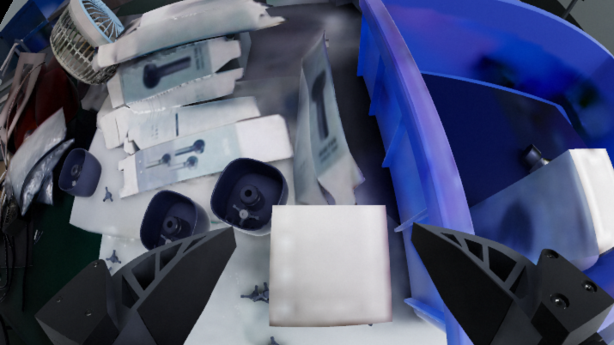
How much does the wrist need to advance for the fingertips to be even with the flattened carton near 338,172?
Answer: 13.7 cm
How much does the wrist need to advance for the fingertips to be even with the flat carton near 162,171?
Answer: 22.8 cm
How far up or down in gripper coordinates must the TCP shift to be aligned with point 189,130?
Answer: up by 4.2 cm
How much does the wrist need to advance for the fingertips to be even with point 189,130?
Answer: 26.9 cm
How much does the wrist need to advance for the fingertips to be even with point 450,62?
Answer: 33.4 cm
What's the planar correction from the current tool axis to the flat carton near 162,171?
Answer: left by 24.8 cm; down by 1.5 cm
